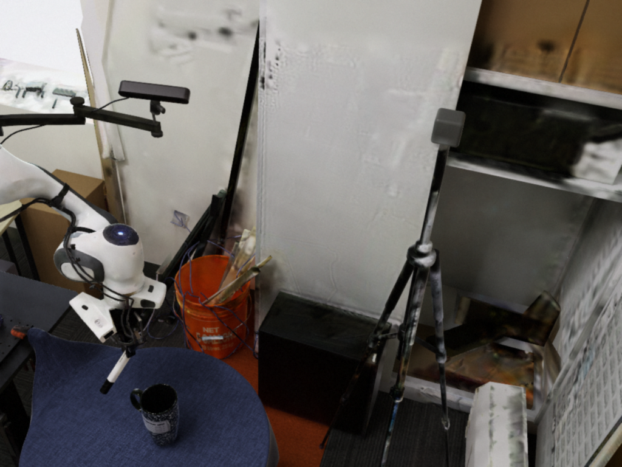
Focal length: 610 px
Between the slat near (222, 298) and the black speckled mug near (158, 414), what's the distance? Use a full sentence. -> From the slat near (222, 298) to the black speckled mug near (158, 414) it is 0.98 metres.
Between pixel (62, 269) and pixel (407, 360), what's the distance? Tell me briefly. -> From pixel (62, 269) to pixel (407, 360) it is 0.89 metres.
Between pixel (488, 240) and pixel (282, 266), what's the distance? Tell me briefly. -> From pixel (488, 240) to pixel (282, 266) it is 1.03 metres.
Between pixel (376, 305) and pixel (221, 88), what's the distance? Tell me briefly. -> From pixel (376, 305) to pixel (221, 88) it is 0.98 metres.
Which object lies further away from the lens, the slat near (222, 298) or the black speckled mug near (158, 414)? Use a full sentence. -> From the camera's viewpoint, the farther of the slat near (222, 298) and the black speckled mug near (158, 414) is the slat.
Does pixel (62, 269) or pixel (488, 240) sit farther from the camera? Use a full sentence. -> In terms of distance to the camera, between pixel (62, 269) and pixel (488, 240) the larger belongs to pixel (488, 240).
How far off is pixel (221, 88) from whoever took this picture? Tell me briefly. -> The depth of pixel (221, 88) is 2.26 metres.
